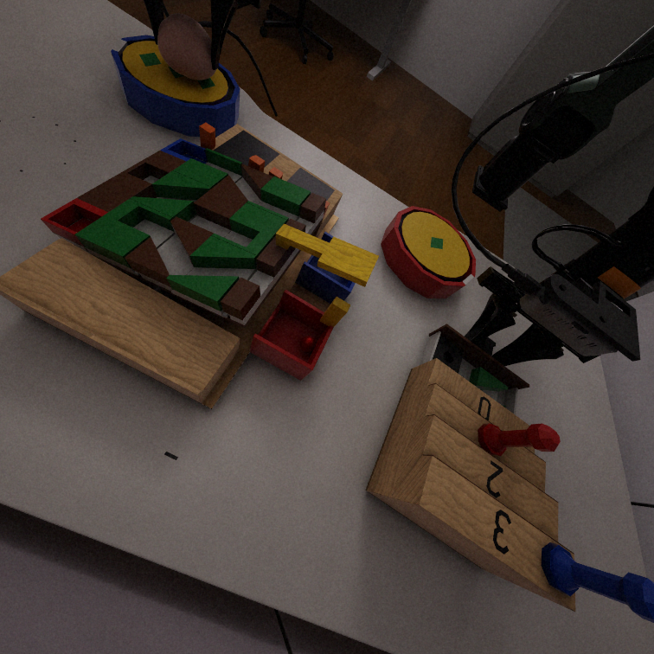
what depth is the surface at (169, 180) at
[metres] No need to be exact. Leave out the unit.
0.26
Could you tell me how far apart the wooden stepped box at (447, 418) and the blue peg at (615, 586) really are (metres)? No need to be exact. Leave out the unit.
0.14
checking depth order, the red pawn at (532, 437) or the surface at (213, 47) nearer the camera?
red pawn at (532, 437)
What's the z-distance of the blue peg at (615, 586) from the camera (metres)? No need to be exact. Leave out the unit.
0.17
How far does the yellow disc at (452, 255) sit from the red pawn at (532, 437) (metres)? No need to be exact. Leave out the unit.
0.28
depth of the maze at (115, 304)
[metres] No need to be exact. Leave out the unit.
0.21
how far between the maze at (115, 304) and the blue round container at (227, 113)
[metres] No need to be exact. Leave out the unit.
0.33
Guess how far the blue round container at (227, 113) is from the lens. [metres] No need to be exact. Leave out the unit.
0.37
